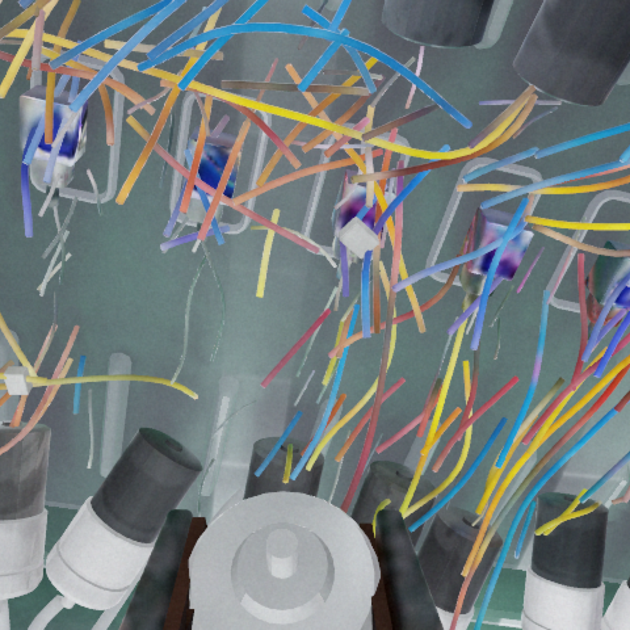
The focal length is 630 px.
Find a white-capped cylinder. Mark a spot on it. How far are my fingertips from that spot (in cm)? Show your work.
Where the fingertips would meet: at (285, 581), depth ≈ 10.3 cm
White-capped cylinder: at (106, 542), depth ≈ 19.0 cm
Ahead = object depth - fingertip depth = 19.0 - 10.3 = 8.7 cm
Right of the fingertips ≈ -5.5 cm
Down from the fingertips ≈ 2.5 cm
Total distance = √(ahead² + right² + down²) = √(8.7² + (-5.5)² + 2.5²) = 10.6 cm
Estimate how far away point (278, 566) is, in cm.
8.0
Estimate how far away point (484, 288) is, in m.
0.159
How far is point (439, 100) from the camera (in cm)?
13.4
